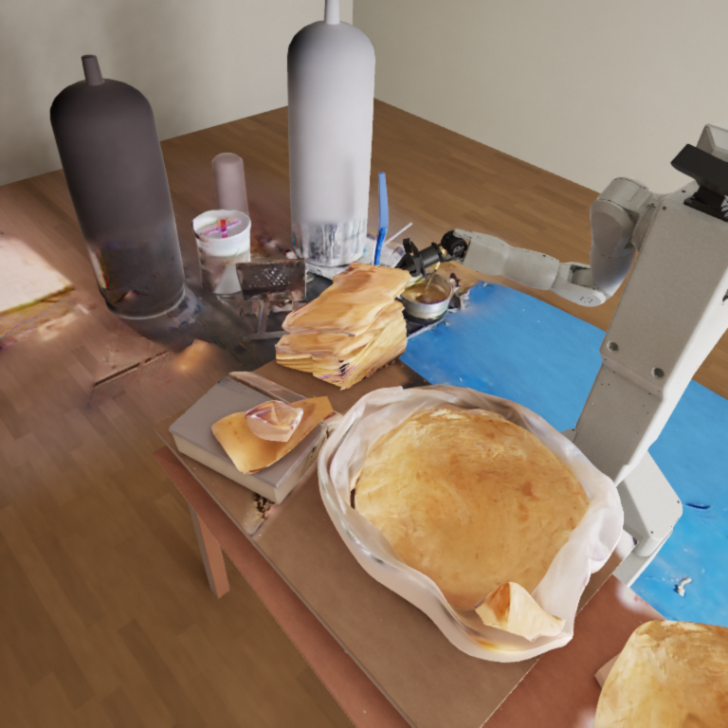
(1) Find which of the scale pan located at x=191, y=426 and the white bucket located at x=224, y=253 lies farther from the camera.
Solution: The white bucket
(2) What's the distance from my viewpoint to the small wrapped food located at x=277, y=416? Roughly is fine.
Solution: Approx. 1.5 m
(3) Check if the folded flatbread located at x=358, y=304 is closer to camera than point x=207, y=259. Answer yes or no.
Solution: Yes
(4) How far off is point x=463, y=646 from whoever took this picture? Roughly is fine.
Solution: Approx. 1.2 m
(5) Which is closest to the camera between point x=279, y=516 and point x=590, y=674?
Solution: Point x=590, y=674
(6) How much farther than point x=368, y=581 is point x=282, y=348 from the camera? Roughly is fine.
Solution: Approx. 0.5 m
